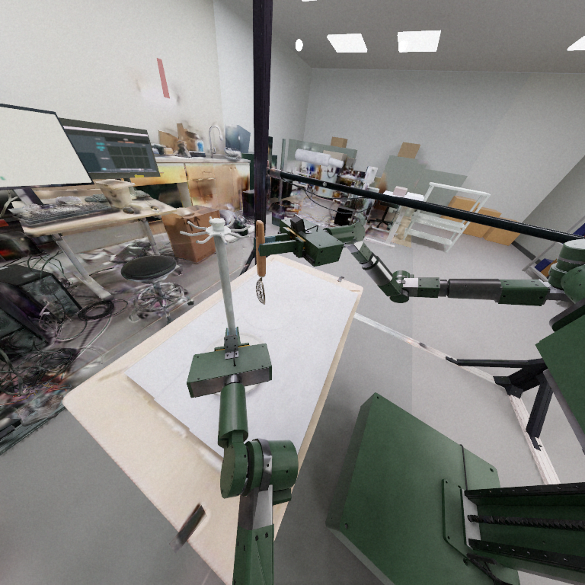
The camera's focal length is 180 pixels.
The camera sees the white stand at <221, 242> at a depth of 31 centimetres.
Seen from the camera, the wooden handled mesh strainer at <258, 235> lies at a depth of 34 centimetres.
Looking through the camera, pixel <403, 572> is about 53 centimetres away.
The image puts pixel <439, 568> at a depth of 54 centimetres.
Relative to the camera, pixel <509, 497> sits at a depth of 52 centimetres.
The depth of pixel <20, 316> is 109 centimetres.
Pixel <308, 395> lies at roughly 52 centimetres from the camera.
Looking through the camera, pixel <282, 315> is about 74 centimetres away.
